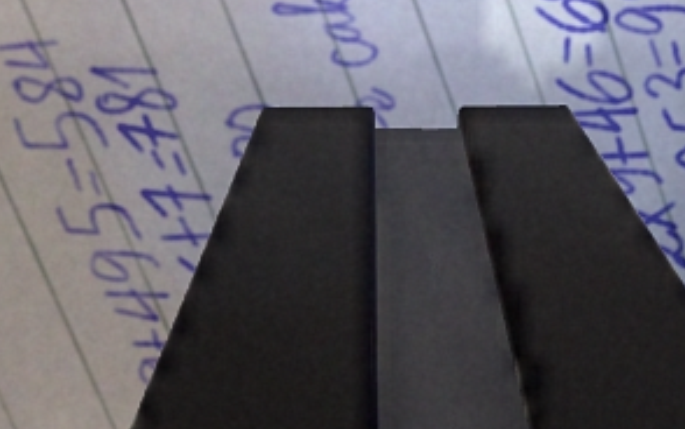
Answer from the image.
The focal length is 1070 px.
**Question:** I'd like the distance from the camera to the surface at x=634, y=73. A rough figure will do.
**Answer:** 3 in

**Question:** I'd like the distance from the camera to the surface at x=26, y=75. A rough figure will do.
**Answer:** 3 in

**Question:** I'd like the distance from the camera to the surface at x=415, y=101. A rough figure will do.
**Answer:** 3 in

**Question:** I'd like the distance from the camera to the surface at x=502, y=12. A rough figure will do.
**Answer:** 3 in

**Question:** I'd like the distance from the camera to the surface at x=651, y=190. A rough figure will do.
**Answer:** 3 in

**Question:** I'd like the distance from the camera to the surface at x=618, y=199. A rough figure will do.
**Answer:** 2 in

